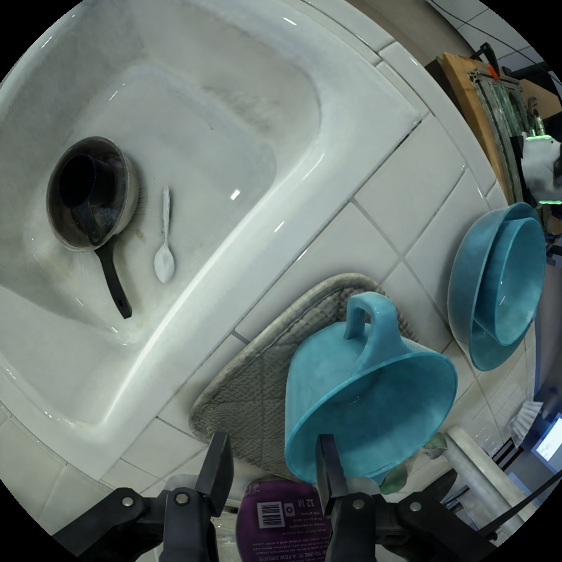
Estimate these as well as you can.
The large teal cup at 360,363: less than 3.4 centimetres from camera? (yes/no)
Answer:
no
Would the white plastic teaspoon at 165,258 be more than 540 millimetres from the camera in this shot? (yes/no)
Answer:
no
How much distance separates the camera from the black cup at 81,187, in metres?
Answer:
0.261 metres
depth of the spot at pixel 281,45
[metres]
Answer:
0.108 metres
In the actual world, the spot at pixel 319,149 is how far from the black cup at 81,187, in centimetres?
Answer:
37.0 centimetres
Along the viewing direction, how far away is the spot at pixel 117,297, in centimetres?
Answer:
27.7 centimetres
